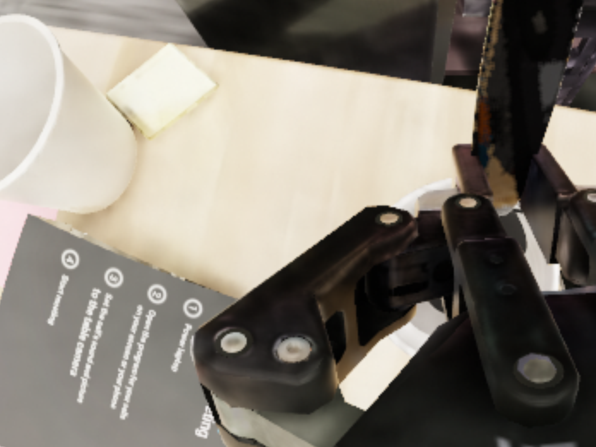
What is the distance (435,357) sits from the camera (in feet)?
0.275

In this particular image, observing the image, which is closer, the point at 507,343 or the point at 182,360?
the point at 507,343

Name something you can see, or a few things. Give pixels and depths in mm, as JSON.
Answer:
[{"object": "cup", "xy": [53, 154], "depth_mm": 260}]

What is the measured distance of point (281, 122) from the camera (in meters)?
0.351

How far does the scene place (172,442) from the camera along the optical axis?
320mm

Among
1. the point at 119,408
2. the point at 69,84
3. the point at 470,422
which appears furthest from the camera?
the point at 119,408

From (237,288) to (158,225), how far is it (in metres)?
0.067

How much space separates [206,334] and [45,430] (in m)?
0.284

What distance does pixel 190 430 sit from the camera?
322 mm

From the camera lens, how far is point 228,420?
9.0 centimetres

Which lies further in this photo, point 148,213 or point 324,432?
point 148,213

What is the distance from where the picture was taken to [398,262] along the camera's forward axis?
11.6cm

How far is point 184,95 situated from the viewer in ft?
1.173

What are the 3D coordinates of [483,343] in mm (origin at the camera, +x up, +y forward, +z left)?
(-19, 77, -27)

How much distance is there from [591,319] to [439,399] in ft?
0.105

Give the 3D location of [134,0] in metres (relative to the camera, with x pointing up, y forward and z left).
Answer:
(0.660, 1.562, 0.534)

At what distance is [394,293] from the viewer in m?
0.120

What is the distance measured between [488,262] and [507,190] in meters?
0.074
